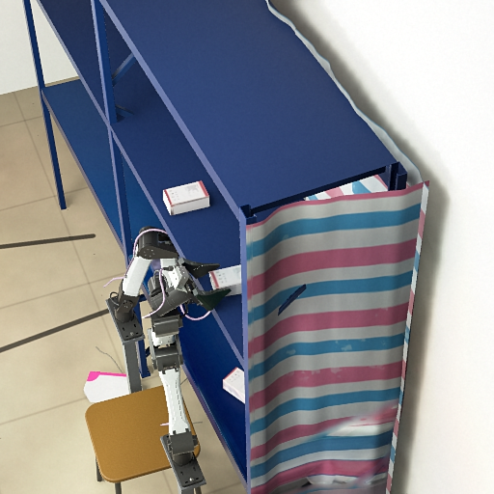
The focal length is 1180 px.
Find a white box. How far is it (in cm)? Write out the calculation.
Pixel: (182, 194)
Edges: (165, 203), (207, 193)
Apparent size = sqrt((207 - 165)^2 + (203 - 193)^2) = 43 px
Physical size ≈ 13.0 cm
Depth = focal length * physical size / apparent size = 1180 * 13.0 / 43 = 356.7 cm
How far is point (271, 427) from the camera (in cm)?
330.4
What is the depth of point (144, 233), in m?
3.784
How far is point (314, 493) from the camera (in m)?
3.665
